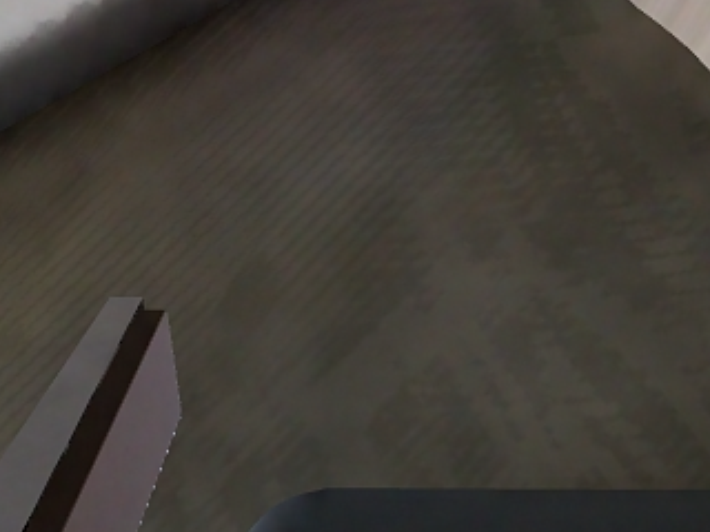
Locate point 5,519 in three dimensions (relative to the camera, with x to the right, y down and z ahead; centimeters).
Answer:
(-2.9, 2.1, 9.0)

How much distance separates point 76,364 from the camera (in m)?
0.111

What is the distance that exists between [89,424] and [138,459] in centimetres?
1.0

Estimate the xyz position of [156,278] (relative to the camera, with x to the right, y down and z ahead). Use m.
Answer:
(-0.035, 0.002, 0.187)

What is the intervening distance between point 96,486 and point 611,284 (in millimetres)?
91

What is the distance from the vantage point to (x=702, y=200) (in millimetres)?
163

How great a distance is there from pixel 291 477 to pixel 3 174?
94 mm

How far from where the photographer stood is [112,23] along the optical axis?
8.39 inches

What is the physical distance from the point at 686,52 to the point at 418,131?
1.95 inches

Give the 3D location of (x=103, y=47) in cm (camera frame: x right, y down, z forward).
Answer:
(-5.1, -4.4, 21.6)

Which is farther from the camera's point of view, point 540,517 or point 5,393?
point 5,393

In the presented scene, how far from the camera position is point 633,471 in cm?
14.5

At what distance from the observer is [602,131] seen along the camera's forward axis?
176 millimetres

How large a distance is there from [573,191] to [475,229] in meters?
0.017

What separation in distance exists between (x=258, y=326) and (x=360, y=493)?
0.145m

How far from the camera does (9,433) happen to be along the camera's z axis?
0.589 ft

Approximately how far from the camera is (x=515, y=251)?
0.553 ft

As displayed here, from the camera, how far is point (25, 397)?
0.598ft

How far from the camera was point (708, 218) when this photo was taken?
0.529 feet
